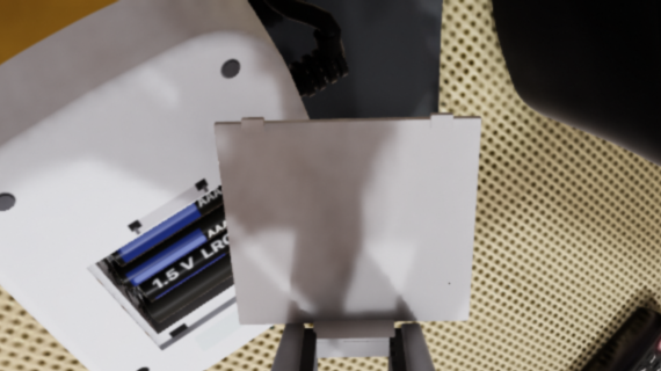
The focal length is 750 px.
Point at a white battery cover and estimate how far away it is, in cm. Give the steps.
Location: (292, 211)
Edge pixels: (228, 239), (474, 233)
Apparent size = √((474 − 228)² + (239 − 233)²) = 246 px
Real size ≈ 5.4 cm
Depth = focal length × real size / apparent size = 750 × 5.4 / 246 = 16.5 cm
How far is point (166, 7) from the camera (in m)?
0.183
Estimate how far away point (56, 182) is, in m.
0.178
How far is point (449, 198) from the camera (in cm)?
15.9
